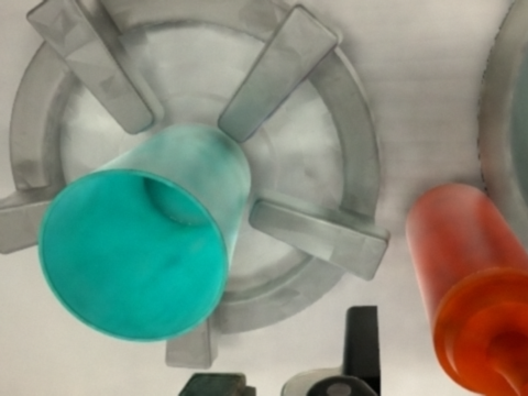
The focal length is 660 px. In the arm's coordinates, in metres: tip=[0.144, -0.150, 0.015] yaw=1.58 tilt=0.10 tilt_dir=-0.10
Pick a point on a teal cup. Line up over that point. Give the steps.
Teal cup: at (160, 245)
Where the gripper would land: (447, 206)
Offset right in the image ≈ -0.098 m
Offset up in the image ≈ 0.002 m
Image right, in the arm's axes = (cos(yaw), sin(yaw)) = (cos(1.58), sin(1.58)) = (-0.009, 1.000)
Image up, in the arm's axes = (-sin(yaw), cos(yaw)) = (-1.000, -0.009)
Move = offset right * image right + offset up * image up = -0.098 * (-0.009, 1.000) + 0.002 * (-1.000, -0.009) = (-0.001, -0.098) m
Target = tip + move = (0.144, -0.150) + (-0.001, -0.098) = (0.143, -0.248) m
Length of the move = sqrt((-0.001)^2 + (-0.098)^2) = 0.098 m
Already lined up (within 0.02 m)? 0.098 >= 0.02, so no
